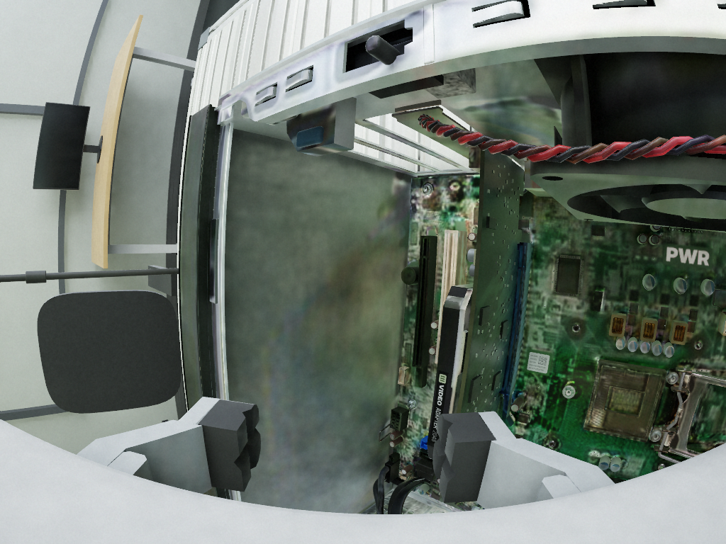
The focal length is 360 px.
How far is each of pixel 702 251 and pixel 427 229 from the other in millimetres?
175

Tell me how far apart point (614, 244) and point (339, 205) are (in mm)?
157

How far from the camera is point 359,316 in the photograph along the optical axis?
0.223m

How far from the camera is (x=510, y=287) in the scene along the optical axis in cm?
18.2

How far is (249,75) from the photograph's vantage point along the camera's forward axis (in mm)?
419

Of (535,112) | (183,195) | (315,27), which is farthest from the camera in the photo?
(315,27)

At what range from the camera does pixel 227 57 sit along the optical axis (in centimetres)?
46.6

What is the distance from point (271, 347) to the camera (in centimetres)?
17.4

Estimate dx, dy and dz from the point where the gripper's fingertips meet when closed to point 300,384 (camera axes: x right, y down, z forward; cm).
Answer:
(-3.1, 2.1, 10.3)

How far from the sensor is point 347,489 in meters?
0.232

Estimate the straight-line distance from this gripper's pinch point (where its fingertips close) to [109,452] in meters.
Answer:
0.059

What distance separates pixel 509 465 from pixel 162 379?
1.432m

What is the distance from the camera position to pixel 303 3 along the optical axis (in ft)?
1.138

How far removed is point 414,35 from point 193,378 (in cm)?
14.1

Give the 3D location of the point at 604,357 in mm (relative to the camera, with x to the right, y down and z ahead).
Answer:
(135, 48, 165)

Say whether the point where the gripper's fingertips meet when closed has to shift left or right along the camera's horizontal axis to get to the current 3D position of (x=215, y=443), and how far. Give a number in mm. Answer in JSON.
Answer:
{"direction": "left", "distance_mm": 29}

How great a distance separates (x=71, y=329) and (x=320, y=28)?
1250 millimetres

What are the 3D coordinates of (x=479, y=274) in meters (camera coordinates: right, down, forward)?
(0.049, 0.001, 0.145)

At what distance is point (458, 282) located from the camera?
0.703 ft

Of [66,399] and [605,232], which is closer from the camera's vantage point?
[605,232]

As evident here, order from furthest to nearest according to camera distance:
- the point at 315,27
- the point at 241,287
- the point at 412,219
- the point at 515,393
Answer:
the point at 315,27 > the point at 412,219 > the point at 515,393 > the point at 241,287

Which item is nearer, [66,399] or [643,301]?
[643,301]

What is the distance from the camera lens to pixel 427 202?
0.781ft

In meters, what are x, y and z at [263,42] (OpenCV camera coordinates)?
(-0.134, -0.310, 0.400)

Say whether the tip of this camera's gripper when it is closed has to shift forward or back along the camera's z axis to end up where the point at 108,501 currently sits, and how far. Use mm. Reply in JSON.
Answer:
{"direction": "back", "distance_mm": 59}

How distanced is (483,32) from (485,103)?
0.059 metres

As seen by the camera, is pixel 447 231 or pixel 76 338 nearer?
pixel 447 231
